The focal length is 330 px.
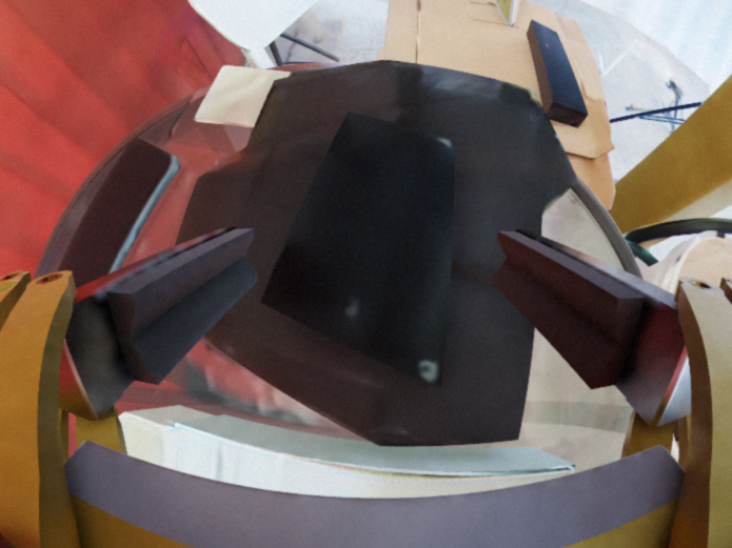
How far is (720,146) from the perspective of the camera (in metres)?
0.288

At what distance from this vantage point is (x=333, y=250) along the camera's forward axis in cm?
13.8

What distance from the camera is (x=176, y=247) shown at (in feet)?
0.265

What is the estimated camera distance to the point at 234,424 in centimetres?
15.7

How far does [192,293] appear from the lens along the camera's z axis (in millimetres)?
78

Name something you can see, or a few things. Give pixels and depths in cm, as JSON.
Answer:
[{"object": "black rectangular slab", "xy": [396, 289], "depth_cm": 13.1}, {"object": "small flat cream square", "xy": [238, 90], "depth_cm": 22.4}]

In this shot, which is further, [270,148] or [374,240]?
[270,148]

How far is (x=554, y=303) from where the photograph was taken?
7.6cm

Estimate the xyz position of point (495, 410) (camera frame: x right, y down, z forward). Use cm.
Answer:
(6.4, 6.8, 14.3)

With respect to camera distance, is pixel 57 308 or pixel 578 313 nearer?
pixel 57 308

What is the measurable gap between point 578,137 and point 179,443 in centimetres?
49.8

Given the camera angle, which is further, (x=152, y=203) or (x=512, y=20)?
(x=512, y=20)

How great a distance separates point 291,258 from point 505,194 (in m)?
0.135

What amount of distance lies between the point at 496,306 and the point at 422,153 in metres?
0.090

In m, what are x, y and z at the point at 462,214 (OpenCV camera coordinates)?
(0.057, -0.036, 0.185)

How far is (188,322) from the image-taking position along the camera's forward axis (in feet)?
0.234

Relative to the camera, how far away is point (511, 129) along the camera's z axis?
0.575ft

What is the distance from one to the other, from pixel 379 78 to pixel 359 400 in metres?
0.196
